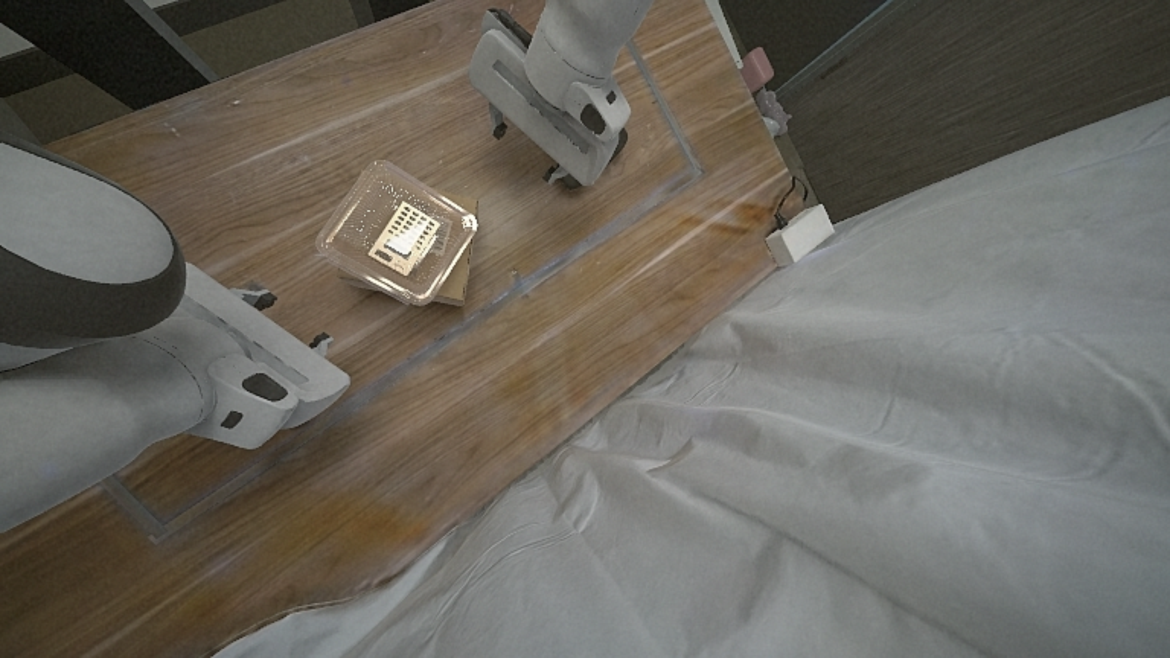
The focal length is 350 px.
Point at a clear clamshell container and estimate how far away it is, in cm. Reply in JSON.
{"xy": [390, 229], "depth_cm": 41.5}
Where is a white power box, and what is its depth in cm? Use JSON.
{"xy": [806, 226], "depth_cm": 75.7}
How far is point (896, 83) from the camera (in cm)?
146.3
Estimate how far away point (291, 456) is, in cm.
51.5
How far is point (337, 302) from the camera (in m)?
0.535
